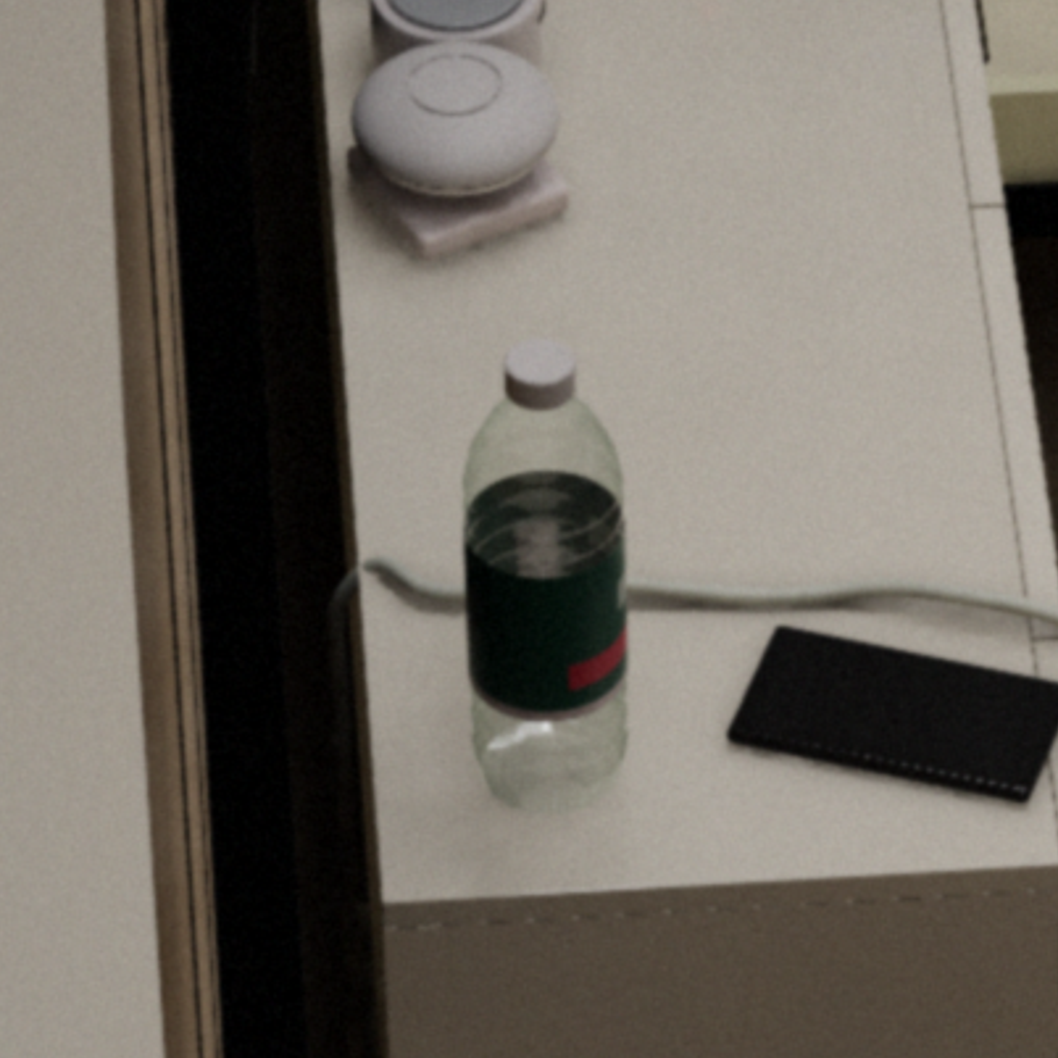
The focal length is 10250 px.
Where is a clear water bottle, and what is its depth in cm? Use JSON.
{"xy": [567, 556], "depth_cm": 433.9}
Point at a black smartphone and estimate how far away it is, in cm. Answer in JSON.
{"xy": [840, 690], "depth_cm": 449.6}
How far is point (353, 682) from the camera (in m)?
4.952
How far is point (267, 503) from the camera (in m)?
4.267
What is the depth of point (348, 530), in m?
5.014
